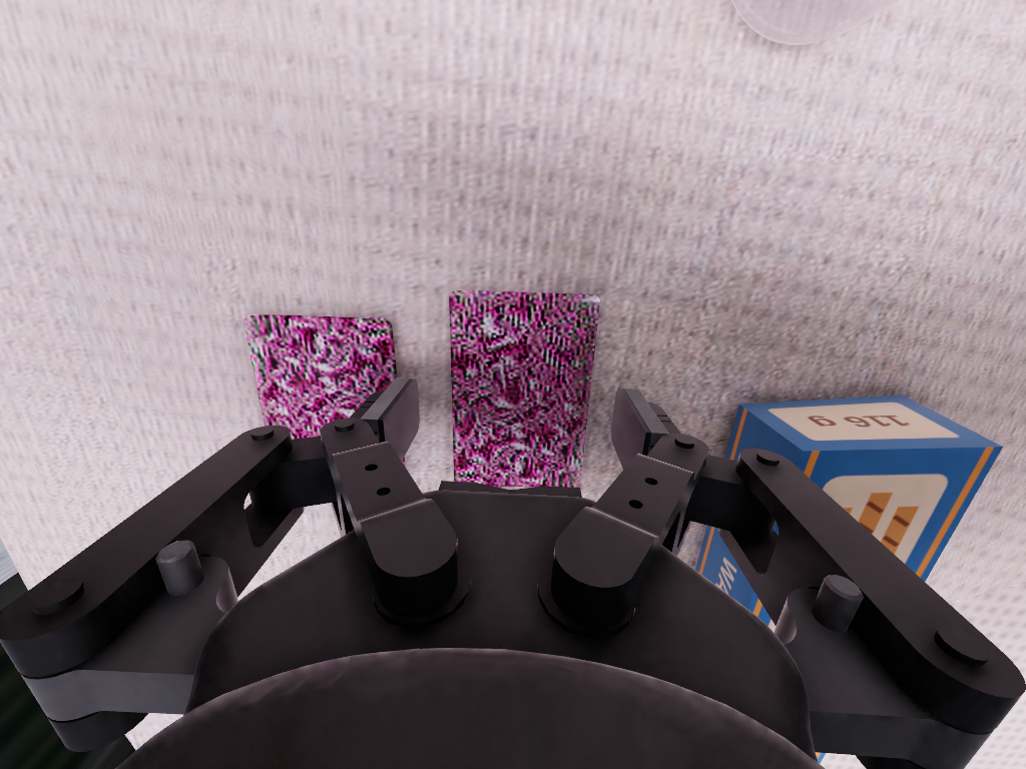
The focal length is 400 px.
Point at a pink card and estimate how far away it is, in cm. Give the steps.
Pixel: (517, 362)
Edge pixels: (451, 387), (590, 391)
Size in the image = sqrt((590 - 451)^2 + (391 - 387)^2) = 139 px
Actual size: about 5.7 cm
Depth = focal length * actual size / size in the image = 400 * 5.7 / 139 = 16.4 cm
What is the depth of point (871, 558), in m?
0.070
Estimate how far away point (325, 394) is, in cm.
16.5
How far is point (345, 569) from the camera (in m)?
0.065
